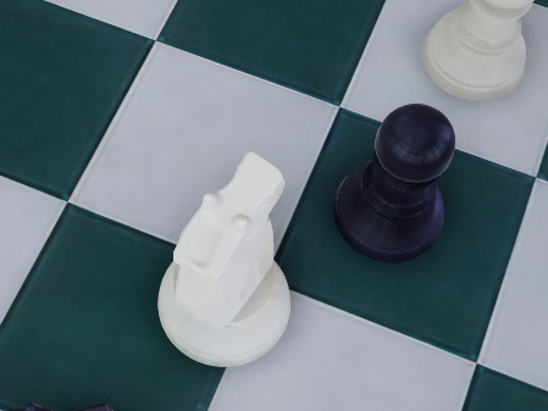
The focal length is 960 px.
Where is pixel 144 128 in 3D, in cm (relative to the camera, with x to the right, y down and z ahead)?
(-2.4, -1.5, 18.1)

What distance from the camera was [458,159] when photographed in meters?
0.18

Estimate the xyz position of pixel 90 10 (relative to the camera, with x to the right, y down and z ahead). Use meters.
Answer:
(-0.037, -0.039, 0.192)

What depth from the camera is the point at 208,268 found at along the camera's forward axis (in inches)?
5.18

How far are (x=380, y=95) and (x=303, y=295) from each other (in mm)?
44

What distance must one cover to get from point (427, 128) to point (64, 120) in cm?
7.1

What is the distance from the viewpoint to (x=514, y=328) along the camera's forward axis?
0.552ft

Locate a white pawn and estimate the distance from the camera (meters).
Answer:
[464,40], 0.180 meters

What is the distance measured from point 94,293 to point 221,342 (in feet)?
0.08

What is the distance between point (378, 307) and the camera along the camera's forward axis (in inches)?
6.63

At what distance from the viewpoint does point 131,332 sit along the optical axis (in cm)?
16.3

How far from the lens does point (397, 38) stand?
193 millimetres

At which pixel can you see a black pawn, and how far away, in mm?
[393,187], 156 mm

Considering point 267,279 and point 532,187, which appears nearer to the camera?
point 267,279

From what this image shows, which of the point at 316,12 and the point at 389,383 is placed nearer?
the point at 389,383

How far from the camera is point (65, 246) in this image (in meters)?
0.17

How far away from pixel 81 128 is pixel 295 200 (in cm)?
4.3

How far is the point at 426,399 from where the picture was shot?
0.531 feet
